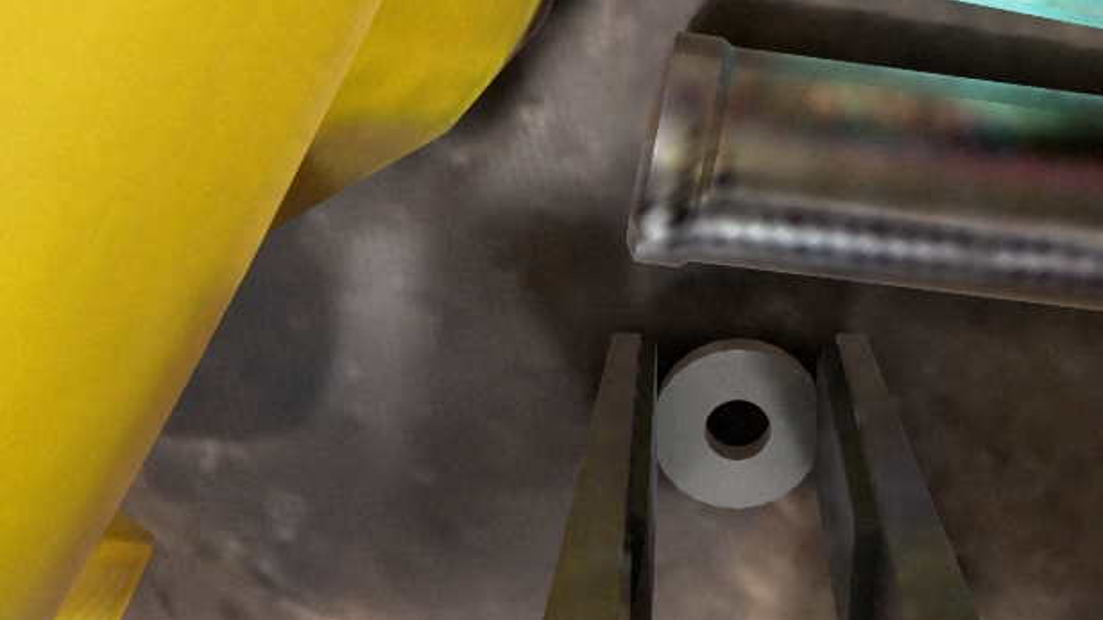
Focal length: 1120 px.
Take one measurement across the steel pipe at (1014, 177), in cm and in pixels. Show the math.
Actual span ≈ 2.9 cm
Edge pixels: (999, 298), (1026, 86)
Span in pixels = √((1026 − 999)² + (298 − 86)²) = 214 px
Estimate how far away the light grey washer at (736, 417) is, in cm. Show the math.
Actual span ≈ 2.7 cm
Edge pixels: (736, 339), (736, 508)
Span in pixels = 508 − 339 = 169 px
Depth = focal length × actual span ÷ span in pixels = 1120 × 2.7 ÷ 169 = 17.9 cm
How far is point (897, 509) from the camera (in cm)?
13.3
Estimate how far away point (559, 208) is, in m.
0.17
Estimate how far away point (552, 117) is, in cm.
16.9
